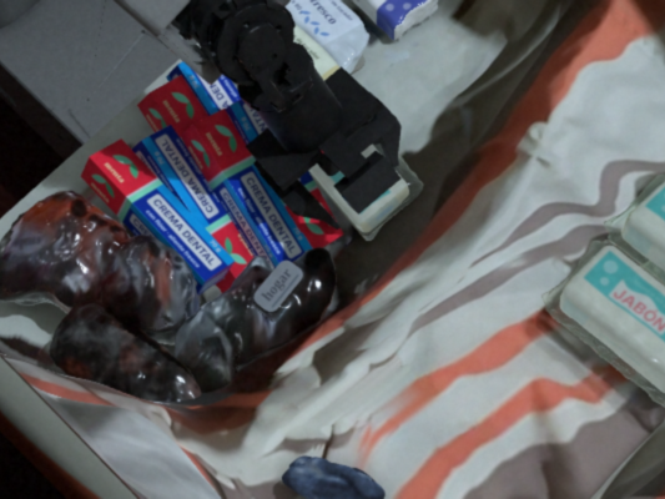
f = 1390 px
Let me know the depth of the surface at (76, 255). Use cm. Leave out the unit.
112.0
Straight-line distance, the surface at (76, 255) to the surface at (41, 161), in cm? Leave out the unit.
75.2
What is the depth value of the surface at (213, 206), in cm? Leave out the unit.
116.0
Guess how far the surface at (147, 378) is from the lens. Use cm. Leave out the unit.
108.5
